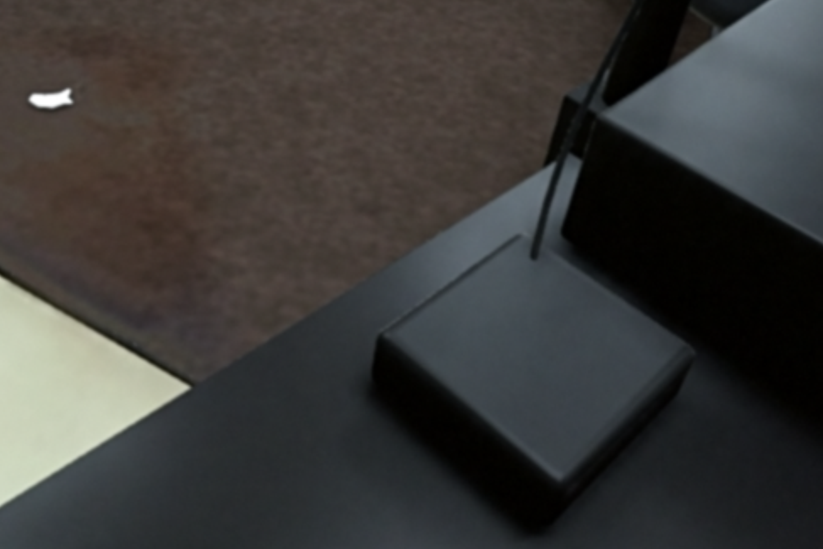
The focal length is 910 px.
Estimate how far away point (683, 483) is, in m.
0.426
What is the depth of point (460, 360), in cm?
42.2
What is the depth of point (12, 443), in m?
1.361
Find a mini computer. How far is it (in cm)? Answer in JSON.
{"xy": [467, 365], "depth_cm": 42.0}
